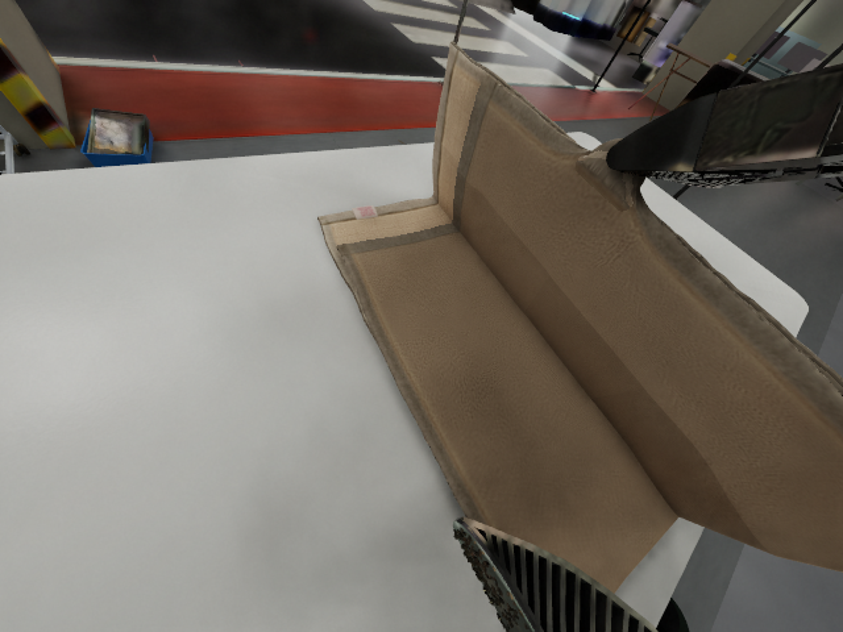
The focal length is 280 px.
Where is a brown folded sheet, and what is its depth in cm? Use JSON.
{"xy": [524, 364], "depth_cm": 28.3}
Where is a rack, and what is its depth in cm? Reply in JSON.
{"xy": [8, 167], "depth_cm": 107.3}
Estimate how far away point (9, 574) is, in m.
0.15
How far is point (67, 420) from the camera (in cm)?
18.3
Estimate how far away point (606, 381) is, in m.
0.24
